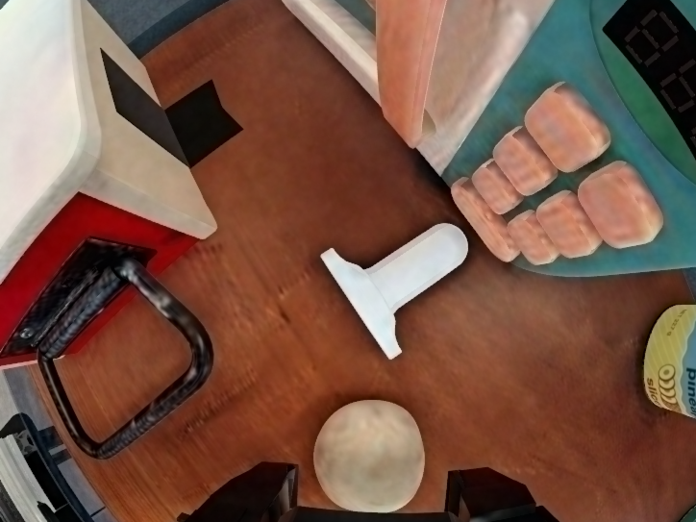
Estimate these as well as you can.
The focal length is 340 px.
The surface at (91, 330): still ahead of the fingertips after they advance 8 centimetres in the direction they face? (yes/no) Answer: no
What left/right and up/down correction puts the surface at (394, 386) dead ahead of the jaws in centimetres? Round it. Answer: That's 1 centimetre to the right and 3 centimetres up.
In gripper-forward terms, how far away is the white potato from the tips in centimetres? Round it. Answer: 1 centimetre more.
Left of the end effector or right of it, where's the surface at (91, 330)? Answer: That's left.
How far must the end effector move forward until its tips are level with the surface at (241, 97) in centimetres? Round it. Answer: 4 centimetres from the fingertips.
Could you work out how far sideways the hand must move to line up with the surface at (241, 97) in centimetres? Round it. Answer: It comes to 7 centimetres to the left.
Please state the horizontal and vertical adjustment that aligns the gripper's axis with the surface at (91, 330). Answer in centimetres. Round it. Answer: The in-plane displacement from the gripper axis to the surface at (91, 330) amounts to 15 centimetres to the left and 4 centimetres up.
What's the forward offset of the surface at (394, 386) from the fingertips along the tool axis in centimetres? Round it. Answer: Estimated 4 centimetres.
